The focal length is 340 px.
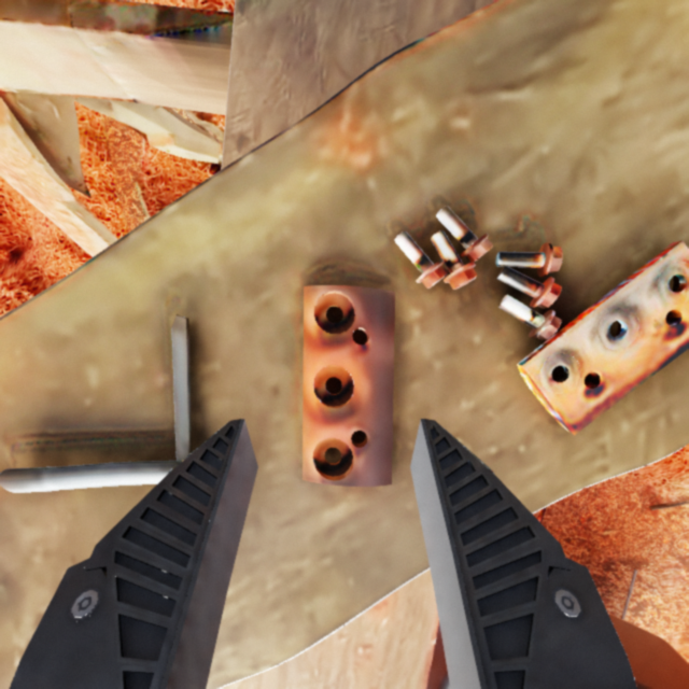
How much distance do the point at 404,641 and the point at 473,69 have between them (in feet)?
0.977

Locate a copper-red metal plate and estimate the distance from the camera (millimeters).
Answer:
(374, 402), 126 millimeters

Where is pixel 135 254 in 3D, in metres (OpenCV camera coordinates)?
(-0.082, -0.035, 0.132)

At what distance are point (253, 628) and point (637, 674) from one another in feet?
3.031

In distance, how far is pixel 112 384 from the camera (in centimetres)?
13.4

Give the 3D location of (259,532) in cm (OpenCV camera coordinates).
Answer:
(-3.4, 7.6, 13.6)

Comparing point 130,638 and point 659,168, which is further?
point 659,168

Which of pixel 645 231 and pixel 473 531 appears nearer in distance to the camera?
pixel 473 531

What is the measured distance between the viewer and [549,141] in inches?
5.01

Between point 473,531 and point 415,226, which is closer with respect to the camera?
point 473,531

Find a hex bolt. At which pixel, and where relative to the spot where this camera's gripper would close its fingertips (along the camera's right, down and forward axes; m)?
(550, 259), offset (0.077, -0.062, 0.002)

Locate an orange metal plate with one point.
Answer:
(650, 339)

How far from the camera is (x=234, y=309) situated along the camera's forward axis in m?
0.134

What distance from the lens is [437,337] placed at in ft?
0.431

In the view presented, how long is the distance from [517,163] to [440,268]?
53 millimetres

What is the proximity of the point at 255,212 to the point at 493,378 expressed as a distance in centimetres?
11.3

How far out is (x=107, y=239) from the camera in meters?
0.530

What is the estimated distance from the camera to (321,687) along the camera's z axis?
0.211 m

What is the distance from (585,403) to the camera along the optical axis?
123 millimetres

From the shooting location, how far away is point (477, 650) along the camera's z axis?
6.3cm
